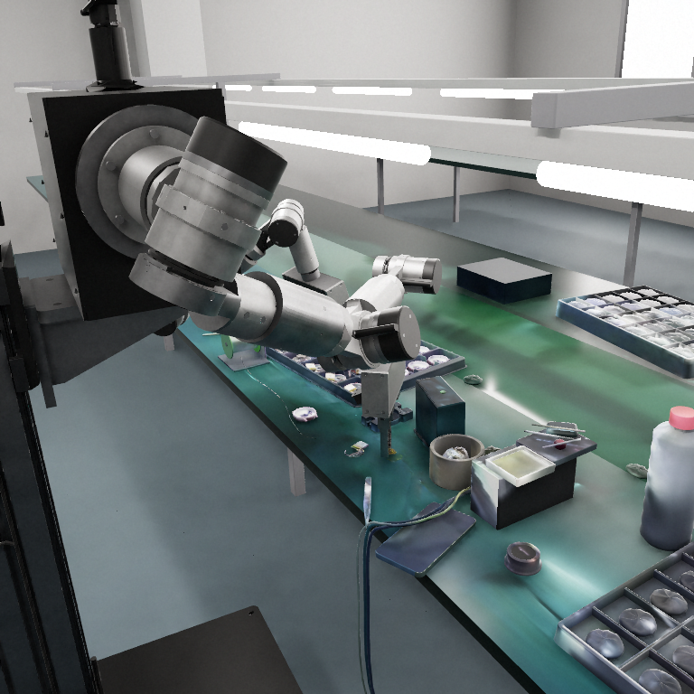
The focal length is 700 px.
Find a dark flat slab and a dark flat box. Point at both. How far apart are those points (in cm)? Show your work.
Dark flat slab: pixel (414, 548), depth ~ 96.6 cm
Dark flat box: pixel (515, 280), depth ~ 193.2 cm
Difference in the image plane ~ 59.1 cm
Depth difference = 193.2 - 96.6 = 96.6 cm
Straight-line distance = sqrt(difference in the image plane**2 + depth difference**2) = sqrt(59.1**2 + 96.6**2) = 113.2 cm
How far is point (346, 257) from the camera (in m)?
2.474
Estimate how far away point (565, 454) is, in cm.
101.5
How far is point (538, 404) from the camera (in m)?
1.372
